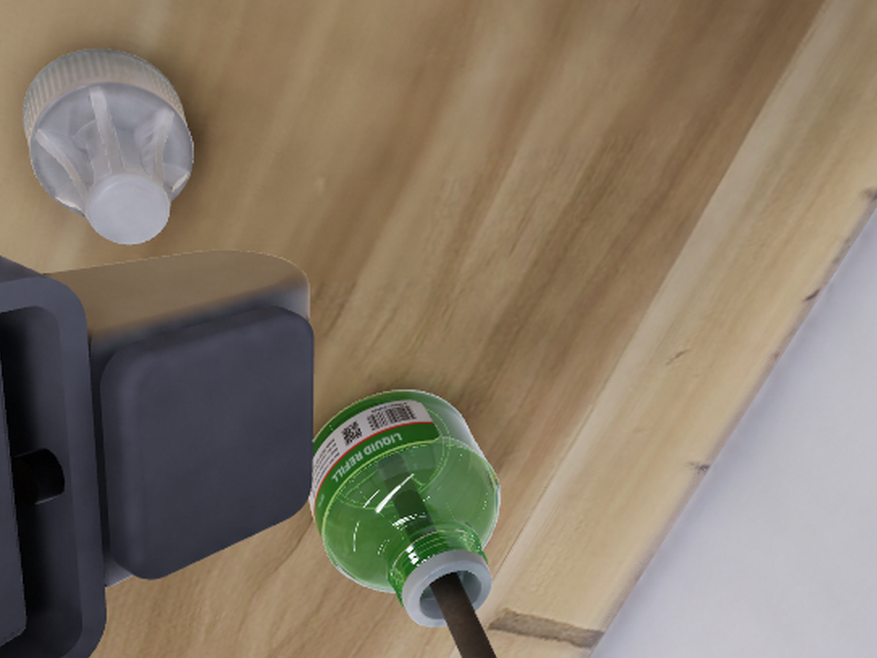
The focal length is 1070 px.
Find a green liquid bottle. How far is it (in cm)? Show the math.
Location: (383, 476)
Opposite edges: (323, 536), (490, 536)
Size in pixels = 490 − 323 = 167 px
Real size ≈ 4.1 cm
Distance = focal length × real size / size in pixels = 1070 × 4.1 / 167 = 26.3 cm
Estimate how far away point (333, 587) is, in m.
0.306
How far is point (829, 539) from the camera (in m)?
0.311
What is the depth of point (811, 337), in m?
0.331
